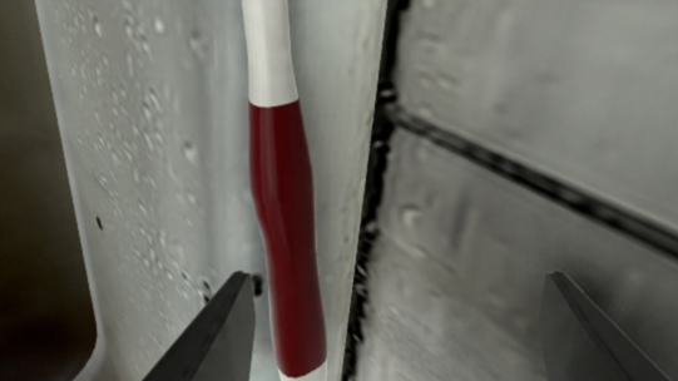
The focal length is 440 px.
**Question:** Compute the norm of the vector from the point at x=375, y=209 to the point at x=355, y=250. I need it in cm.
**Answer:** about 1.3cm

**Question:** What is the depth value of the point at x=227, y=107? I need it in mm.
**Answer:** about 91mm

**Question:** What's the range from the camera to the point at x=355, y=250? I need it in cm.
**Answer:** about 13.1cm

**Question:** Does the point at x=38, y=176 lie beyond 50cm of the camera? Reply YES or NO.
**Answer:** NO

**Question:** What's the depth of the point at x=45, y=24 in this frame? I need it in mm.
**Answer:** about 217mm

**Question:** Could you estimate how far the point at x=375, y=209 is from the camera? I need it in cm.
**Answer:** about 13.1cm

